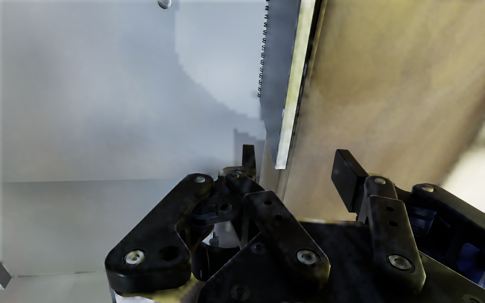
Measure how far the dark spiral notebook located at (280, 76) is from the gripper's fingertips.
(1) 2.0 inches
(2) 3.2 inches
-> 2
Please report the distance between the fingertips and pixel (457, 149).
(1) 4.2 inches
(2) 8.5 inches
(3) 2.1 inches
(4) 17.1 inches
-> 2
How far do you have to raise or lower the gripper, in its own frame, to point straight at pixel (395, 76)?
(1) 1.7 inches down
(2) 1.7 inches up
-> 2
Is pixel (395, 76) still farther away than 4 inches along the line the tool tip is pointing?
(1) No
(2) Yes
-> 1
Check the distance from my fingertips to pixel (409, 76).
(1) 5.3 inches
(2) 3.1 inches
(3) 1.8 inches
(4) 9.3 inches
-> 1
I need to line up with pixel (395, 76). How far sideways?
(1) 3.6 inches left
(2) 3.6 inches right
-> 2
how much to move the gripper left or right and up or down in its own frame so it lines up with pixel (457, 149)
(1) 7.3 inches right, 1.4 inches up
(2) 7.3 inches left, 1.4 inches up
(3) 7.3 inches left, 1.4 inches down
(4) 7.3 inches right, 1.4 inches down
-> 4
